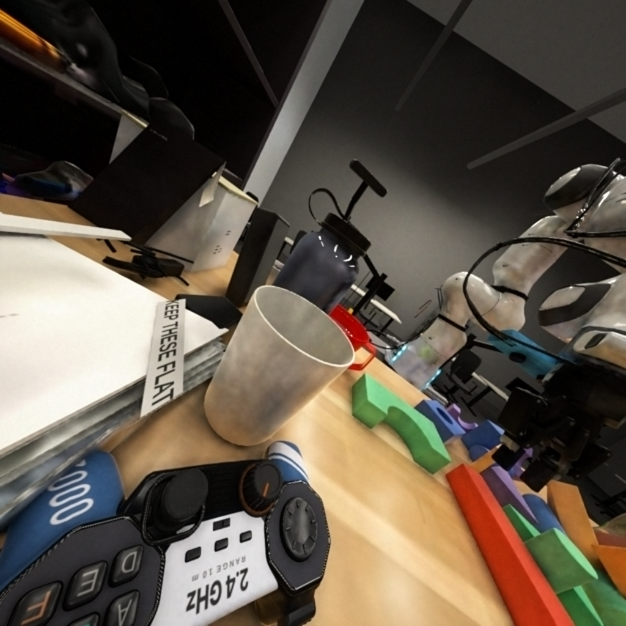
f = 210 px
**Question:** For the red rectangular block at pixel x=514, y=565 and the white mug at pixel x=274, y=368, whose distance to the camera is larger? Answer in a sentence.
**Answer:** I think the red rectangular block.

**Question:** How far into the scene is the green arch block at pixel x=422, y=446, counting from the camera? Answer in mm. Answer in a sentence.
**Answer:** I'd say 309 mm.

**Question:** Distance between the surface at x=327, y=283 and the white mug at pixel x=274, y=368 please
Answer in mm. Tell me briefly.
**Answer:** ~140 mm

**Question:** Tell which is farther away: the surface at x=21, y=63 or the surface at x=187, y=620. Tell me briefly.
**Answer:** Probably the surface at x=21, y=63.

